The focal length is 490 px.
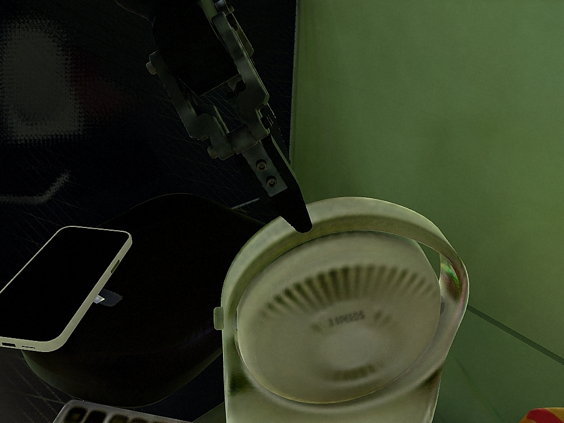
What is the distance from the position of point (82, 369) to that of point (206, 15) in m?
0.324

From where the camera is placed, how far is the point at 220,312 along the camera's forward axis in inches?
13.36

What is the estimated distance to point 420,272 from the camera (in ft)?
1.047

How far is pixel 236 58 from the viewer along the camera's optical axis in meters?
0.200

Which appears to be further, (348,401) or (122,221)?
(122,221)

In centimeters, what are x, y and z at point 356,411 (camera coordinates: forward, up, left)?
(39.0, -16.1, -6.0)

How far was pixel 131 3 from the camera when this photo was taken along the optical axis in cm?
21.2

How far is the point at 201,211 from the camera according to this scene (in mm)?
590

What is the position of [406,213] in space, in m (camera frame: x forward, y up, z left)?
(0.324, -0.002, -0.083)

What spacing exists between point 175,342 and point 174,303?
0.048 meters

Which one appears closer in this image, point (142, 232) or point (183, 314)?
point (183, 314)

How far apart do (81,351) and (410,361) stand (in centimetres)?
26.4

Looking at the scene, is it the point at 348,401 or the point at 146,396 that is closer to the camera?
the point at 348,401

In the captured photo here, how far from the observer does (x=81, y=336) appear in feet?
1.350

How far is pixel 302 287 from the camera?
31.0 centimetres

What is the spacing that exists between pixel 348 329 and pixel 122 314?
8.45 inches

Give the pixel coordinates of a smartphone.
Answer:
(44, 286)

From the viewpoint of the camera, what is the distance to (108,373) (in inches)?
15.79
